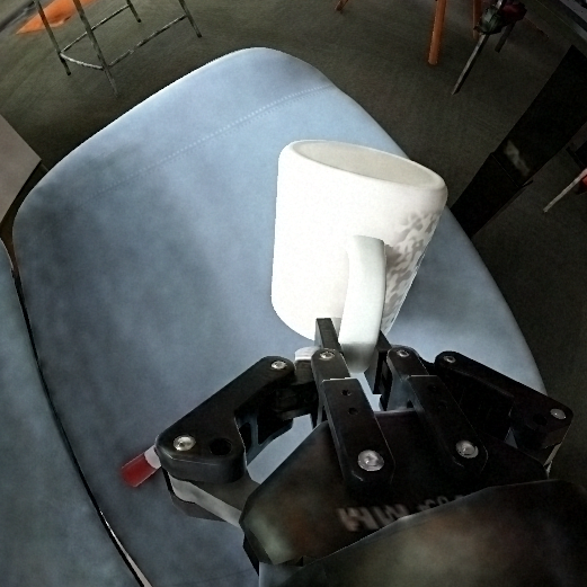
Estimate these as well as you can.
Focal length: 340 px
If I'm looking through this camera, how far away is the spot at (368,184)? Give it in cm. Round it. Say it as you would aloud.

Fourteen centimetres.

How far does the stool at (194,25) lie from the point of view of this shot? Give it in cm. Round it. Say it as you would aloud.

One hundred thirteen centimetres.

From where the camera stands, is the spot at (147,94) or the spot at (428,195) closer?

The spot at (428,195).

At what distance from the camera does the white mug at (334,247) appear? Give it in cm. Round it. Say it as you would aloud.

Sixteen centimetres.

